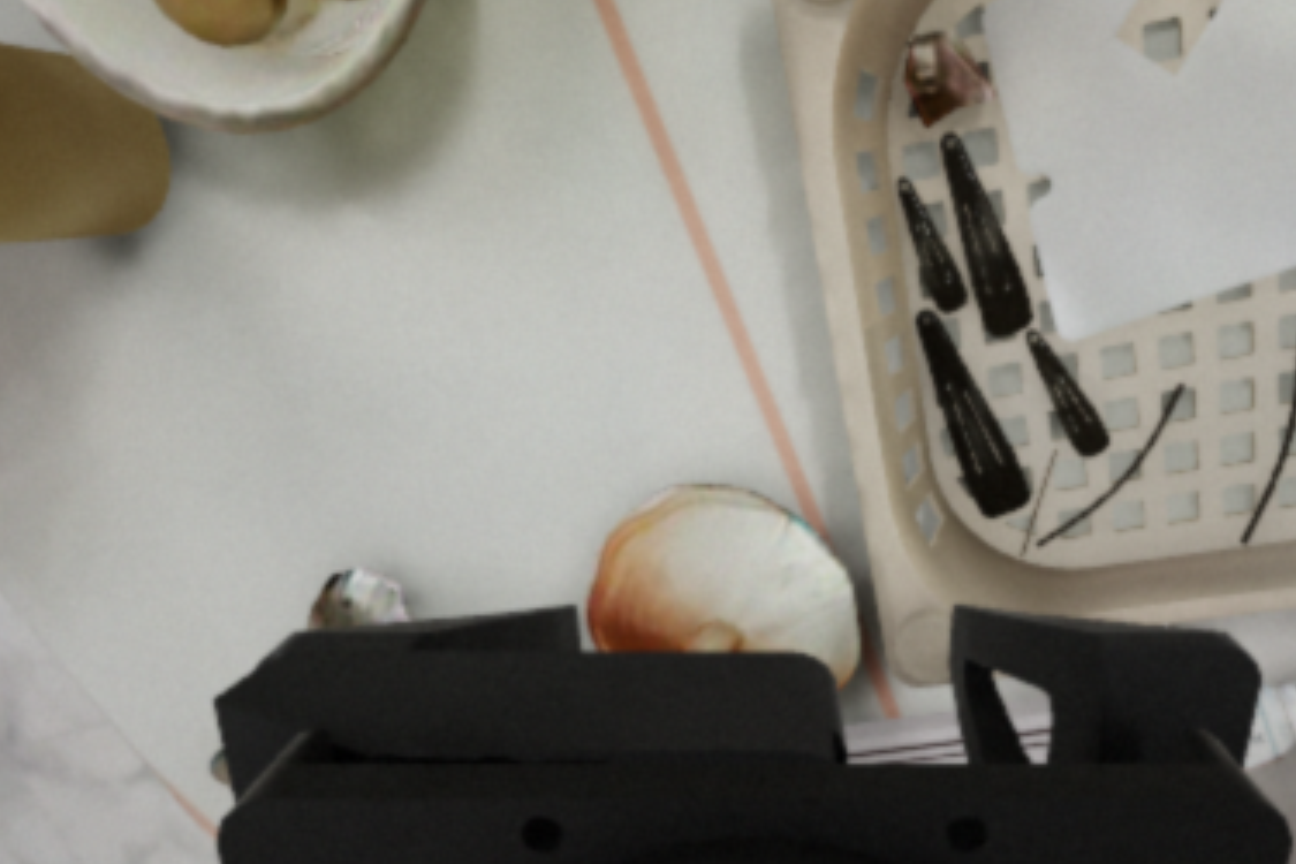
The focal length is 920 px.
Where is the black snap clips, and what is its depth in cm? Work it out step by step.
Location: (962, 177)
Endpoints: (947, 131), (1013, 331)
Size in the image = √((1013 − 947)² + (331 − 131)²) = 211 px
Physical size ≈ 5.0 cm
Distance from the camera = focal length × physical size / size in the image = 920 × 5.0 / 211 = 21.8 cm
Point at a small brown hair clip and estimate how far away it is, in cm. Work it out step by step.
Location: (962, 81)
Endpoints: (906, 87), (973, 59)
Size in the image = √((973 − 906)² + (87 − 59)²) = 73 px
Physical size ≈ 1.5 cm
Distance from the camera = focal length × physical size / size in the image = 920 × 1.5 / 73 = 18.9 cm
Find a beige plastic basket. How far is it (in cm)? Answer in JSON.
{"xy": [1194, 568], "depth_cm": 24.7}
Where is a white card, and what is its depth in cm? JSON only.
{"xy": [1256, 136], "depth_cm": 21.1}
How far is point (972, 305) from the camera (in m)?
0.233
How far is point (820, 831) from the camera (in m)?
0.086
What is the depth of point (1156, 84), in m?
0.209
